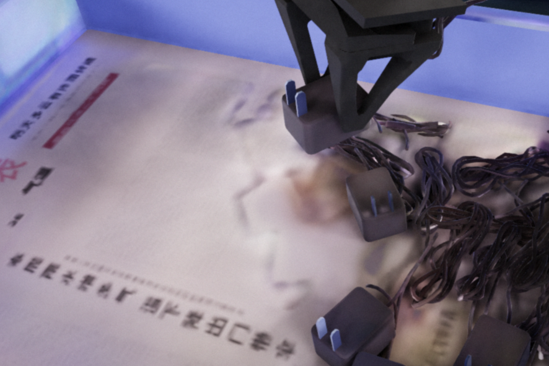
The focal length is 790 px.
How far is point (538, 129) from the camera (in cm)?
64.9
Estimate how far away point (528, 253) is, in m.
0.541
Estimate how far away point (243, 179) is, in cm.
64.9
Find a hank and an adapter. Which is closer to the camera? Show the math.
Hank: at (461, 238), depth ≈ 56.9 cm
Adapter: at (300, 116), depth ≈ 47.0 cm
Compare the depths: 47.0 < 56.9
Closer to the camera: adapter
